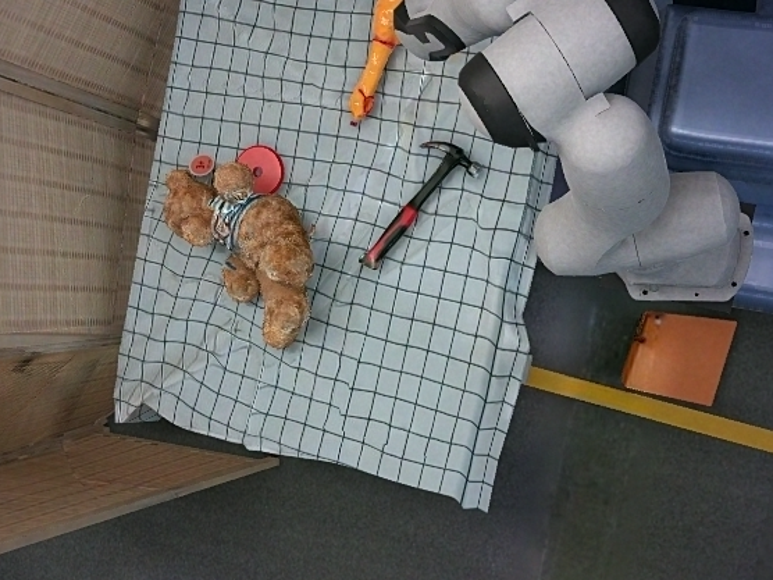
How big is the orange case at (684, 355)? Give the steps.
Real size ≈ 20.1 cm
Edge pixels: (632, 343), (724, 364)
Apparent size = √((724 - 632)² + (364 - 343)²) = 94 px
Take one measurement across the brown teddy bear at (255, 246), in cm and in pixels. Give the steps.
Real size ≈ 34.5 cm
Edge pixels: (189, 164), (309, 313)
Apparent size = √((309 - 189)² + (313 - 164)²) = 191 px
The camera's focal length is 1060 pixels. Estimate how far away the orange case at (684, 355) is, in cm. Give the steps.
Depth = focal length · real size / apparent size = 1060 · 20.1 / 94 = 226.7 cm
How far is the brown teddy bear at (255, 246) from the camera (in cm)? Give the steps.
Depth = focal length · real size / apparent size = 1060 · 34.5 / 191 = 191.5 cm
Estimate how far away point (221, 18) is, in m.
1.934
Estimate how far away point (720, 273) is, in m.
1.591
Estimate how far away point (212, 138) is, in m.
1.942
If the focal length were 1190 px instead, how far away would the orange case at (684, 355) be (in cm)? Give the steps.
Depth = focal length · real size / apparent size = 1190 · 20.1 / 94 = 254.5 cm
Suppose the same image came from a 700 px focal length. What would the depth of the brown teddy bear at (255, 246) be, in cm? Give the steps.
Depth = focal length · real size / apparent size = 700 · 34.5 / 191 = 126.4 cm
